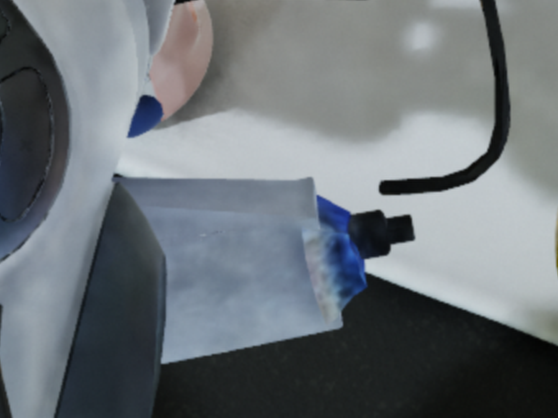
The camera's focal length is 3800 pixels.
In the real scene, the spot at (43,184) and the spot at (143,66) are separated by twelve centimetres, point to point.
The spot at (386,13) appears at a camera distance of one hundred twenty-seven centimetres.
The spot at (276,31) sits one hundred twenty-seven centimetres from the camera.
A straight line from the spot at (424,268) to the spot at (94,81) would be forty centimetres long.
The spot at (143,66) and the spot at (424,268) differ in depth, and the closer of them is the spot at (143,66).
